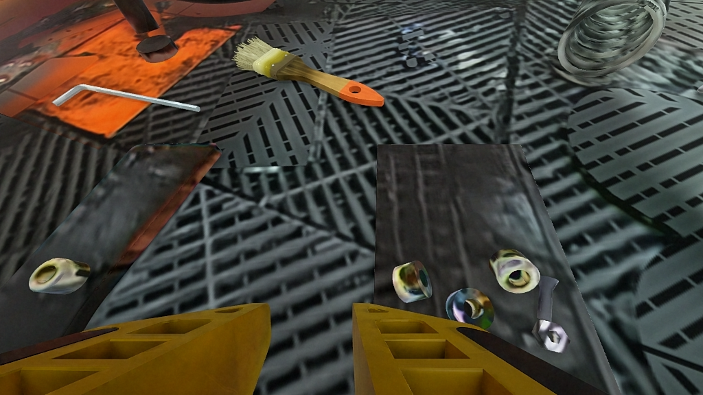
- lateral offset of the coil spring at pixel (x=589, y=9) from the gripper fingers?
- right by 19.9cm
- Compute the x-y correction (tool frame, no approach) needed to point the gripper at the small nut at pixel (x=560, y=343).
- right by 10.9cm / down by 2.9cm
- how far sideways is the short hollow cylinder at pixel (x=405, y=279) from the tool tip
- right by 3.9cm
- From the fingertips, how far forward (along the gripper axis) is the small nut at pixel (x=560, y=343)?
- 2.6cm
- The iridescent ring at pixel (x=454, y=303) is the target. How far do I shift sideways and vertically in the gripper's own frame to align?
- right by 6.2cm / down by 1.3cm
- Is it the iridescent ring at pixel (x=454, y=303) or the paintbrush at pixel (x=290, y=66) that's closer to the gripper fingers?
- the iridescent ring
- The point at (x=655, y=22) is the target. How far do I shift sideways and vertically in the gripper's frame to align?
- right by 22.9cm / up by 15.3cm
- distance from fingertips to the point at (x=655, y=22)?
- 29.4cm
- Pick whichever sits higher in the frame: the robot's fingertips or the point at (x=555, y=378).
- the robot's fingertips
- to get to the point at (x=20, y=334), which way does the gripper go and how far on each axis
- left by 16.3cm / down by 3.8cm / forward by 4.1cm
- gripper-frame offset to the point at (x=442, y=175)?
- right by 7.7cm / up by 4.6cm / forward by 8.9cm
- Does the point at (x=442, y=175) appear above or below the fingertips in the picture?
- above
